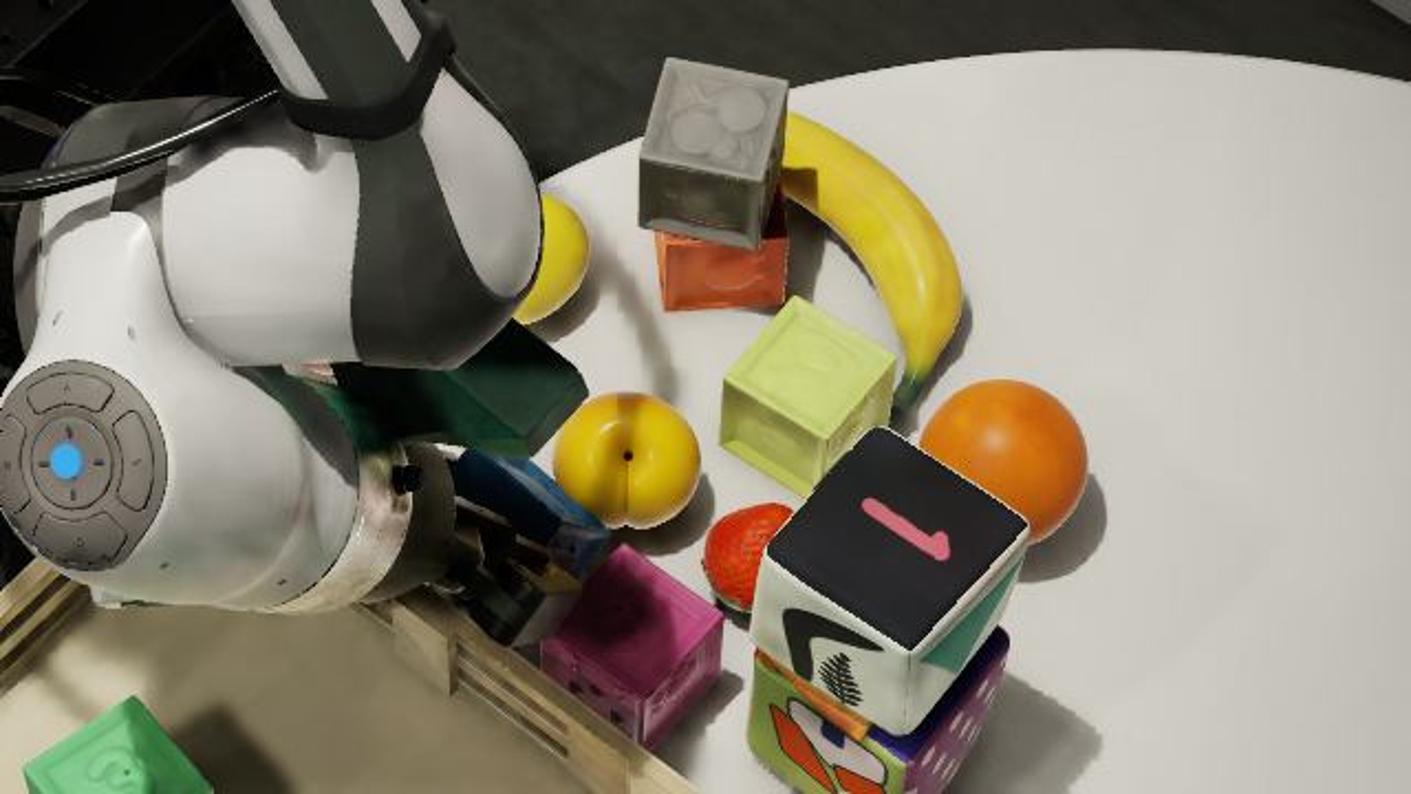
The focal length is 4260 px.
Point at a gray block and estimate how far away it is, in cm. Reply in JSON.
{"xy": [702, 129], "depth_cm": 179.5}
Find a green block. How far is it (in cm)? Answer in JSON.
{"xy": [796, 380], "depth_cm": 179.5}
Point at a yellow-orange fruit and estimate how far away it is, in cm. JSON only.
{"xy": [618, 440], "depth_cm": 177.3}
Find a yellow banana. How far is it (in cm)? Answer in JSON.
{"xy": [931, 281], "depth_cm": 184.3}
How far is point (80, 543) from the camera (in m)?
1.441
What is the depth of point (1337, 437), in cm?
185.0
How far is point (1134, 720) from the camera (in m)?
1.773
